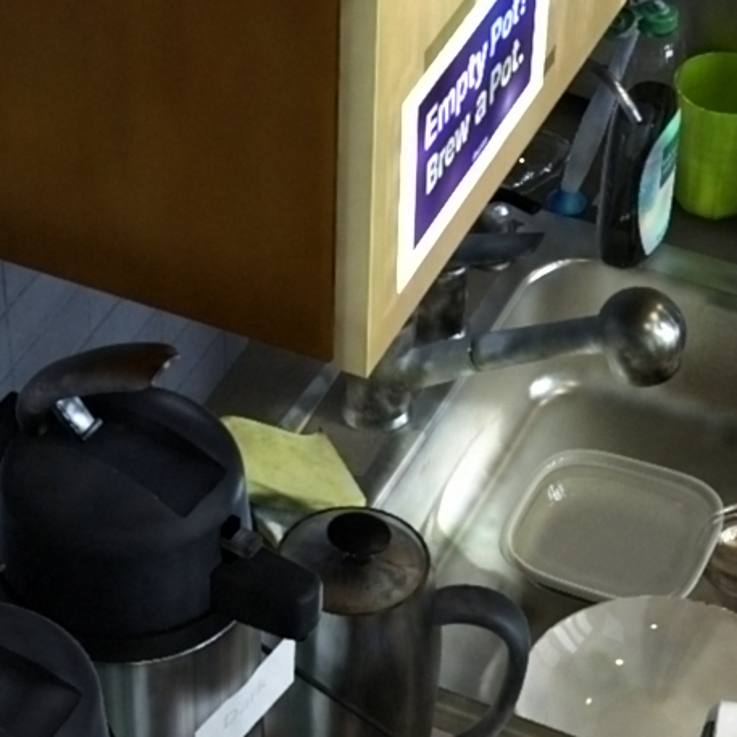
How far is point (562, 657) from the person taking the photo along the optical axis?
2.013 metres

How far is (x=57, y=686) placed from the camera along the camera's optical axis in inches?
52.30

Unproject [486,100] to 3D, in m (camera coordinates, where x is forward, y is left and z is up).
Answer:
(1.429, -0.061, 0.139)

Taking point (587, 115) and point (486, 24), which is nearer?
point (486, 24)

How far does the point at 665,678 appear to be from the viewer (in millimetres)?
2024

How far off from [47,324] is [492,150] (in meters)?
0.408

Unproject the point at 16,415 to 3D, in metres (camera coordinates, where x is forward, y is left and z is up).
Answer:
(1.456, 0.187, -0.025)

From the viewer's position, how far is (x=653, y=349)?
1851 millimetres

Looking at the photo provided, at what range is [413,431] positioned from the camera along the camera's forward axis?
2.046 m

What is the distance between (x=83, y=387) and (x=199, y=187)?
0.126m

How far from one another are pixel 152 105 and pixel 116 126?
2.8 centimetres

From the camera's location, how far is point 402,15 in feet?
4.166

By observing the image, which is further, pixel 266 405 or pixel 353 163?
pixel 266 405

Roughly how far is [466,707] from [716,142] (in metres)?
0.573

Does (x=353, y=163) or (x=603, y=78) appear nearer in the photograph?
(x=353, y=163)

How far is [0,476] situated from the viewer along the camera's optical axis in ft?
4.761

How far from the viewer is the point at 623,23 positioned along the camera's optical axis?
2057 millimetres
